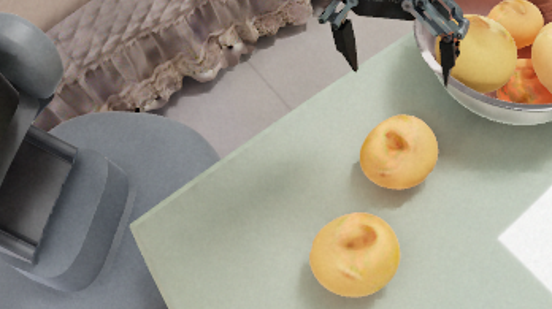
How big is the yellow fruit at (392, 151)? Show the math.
True span ≈ 8.6 cm
Edges: (360, 151), (437, 151)
Span in the image = 437 − 360 = 77 px
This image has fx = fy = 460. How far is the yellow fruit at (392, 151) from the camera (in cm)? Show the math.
Depth = focal length × true span / span in the image = 460 × 8.6 / 77 = 51.4 cm
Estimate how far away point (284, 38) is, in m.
1.28
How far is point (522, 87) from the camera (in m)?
0.51
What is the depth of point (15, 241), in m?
0.56
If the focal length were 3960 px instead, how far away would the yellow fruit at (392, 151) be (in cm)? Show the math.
Depth = focal length × true span / span in the image = 3960 × 8.6 / 77 = 442.3 cm
